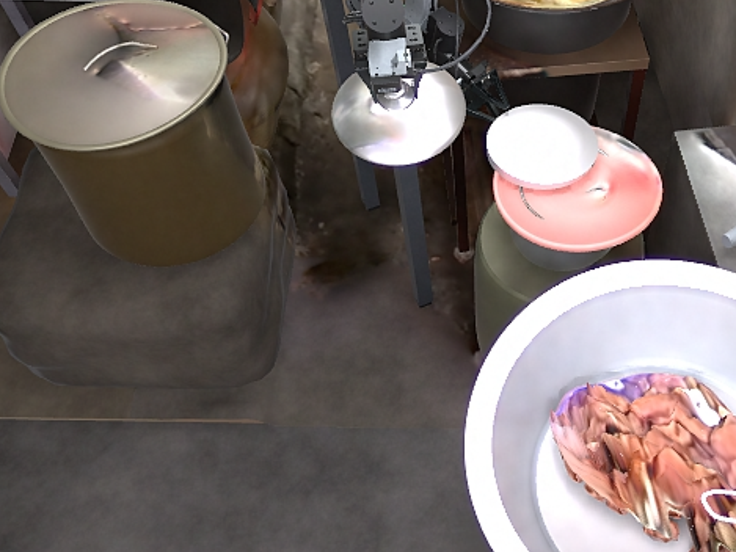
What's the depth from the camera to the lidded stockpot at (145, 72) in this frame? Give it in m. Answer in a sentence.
The photo places the lidded stockpot at (145, 72) at a depth of 1.91 m.
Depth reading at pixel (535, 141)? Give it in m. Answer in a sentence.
The estimated depth of pixel (535, 141) from the camera is 1.76 m.
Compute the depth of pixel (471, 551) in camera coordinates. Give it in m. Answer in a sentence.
The z-distance from the camera to pixel (471, 551) is 1.99 m.
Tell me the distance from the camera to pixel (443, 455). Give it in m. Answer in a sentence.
Along the camera's viewing axis, pixel (443, 455) is 2.15 m out.
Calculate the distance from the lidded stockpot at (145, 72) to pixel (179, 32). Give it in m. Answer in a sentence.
The direct distance between the lidded stockpot at (145, 72) and pixel (179, 32) works out to 0.14 m.
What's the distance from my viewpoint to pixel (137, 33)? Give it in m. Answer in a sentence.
The distance from the camera to pixel (137, 33) is 1.99 m.
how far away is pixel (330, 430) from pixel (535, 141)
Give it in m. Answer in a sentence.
In the real scene, pixel (535, 141) and pixel (330, 430) are separated by 0.94 m, point to point.
